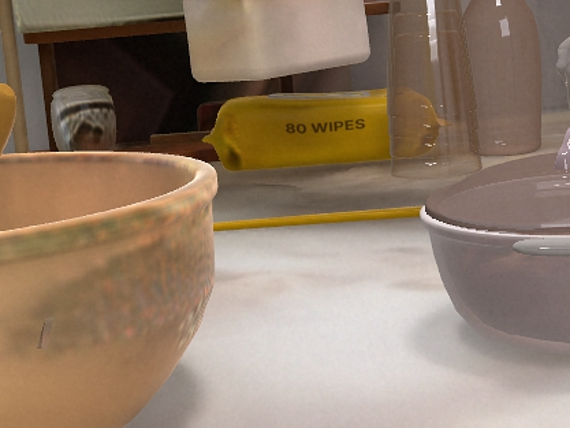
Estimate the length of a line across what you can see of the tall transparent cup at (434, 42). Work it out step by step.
Real size ≈ 6.7 cm
Opposite edges: (388, 47), (467, 40)
Size in pixels = √((467 - 388)² + (47 - 40)²) = 79 px
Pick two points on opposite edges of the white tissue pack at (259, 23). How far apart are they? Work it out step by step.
Real size ≈ 15.7 cm
Opposite edges: (187, 34), (364, 9)
Size in pixels = √((364 - 187)² + (34 - 9)²) = 179 px
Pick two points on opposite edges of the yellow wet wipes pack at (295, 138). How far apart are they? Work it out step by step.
Real size ≈ 6.9 cm
Opposite edges: (292, 93), (298, 166)
Size in pixels = √((298 - 292)² + (166 - 93)²) = 73 px
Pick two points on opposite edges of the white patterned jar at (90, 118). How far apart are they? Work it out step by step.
Real size ≈ 6.5 cm
Opposite edges: (51, 118), (116, 118)
Size in pixels = 116 - 51 = 65 px
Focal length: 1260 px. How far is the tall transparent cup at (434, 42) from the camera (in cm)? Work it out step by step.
Depth = focal length · real size / size in pixels = 1260 · 6.7 / 79 = 106.9 cm
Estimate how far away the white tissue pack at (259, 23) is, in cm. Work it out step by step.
Depth = focal length · real size / size in pixels = 1260 · 15.7 / 179 = 110.5 cm
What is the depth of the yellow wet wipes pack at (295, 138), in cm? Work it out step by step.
Depth = focal length · real size / size in pixels = 1260 · 6.9 / 73 = 119.1 cm
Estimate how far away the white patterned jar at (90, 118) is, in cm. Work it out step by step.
Depth = focal length · real size / size in pixels = 1260 · 6.5 / 65 = 126.0 cm
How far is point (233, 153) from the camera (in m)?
1.15
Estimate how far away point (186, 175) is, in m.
0.57
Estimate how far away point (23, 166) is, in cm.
63.8
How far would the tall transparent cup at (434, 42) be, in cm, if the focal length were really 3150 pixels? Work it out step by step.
Depth = focal length · real size / size in pixels = 3150 · 6.7 / 79 = 267.2 cm
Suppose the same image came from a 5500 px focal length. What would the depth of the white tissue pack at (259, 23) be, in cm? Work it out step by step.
Depth = focal length · real size / size in pixels = 5500 · 15.7 / 179 = 482.4 cm
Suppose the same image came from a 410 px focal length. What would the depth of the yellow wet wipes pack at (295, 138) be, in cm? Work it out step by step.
Depth = focal length · real size / size in pixels = 410 · 6.9 / 73 = 38.8 cm
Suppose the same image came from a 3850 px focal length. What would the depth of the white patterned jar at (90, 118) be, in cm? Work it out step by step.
Depth = focal length · real size / size in pixels = 3850 · 6.5 / 65 = 385.0 cm
